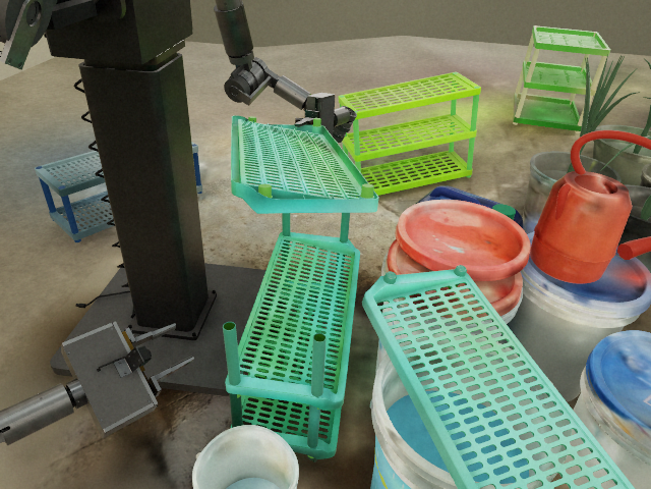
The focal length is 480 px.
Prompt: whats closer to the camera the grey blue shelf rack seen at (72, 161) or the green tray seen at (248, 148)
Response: the green tray

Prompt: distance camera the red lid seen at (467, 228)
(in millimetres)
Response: 1195 millimetres

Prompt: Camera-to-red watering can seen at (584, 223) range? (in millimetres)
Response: 982 millimetres

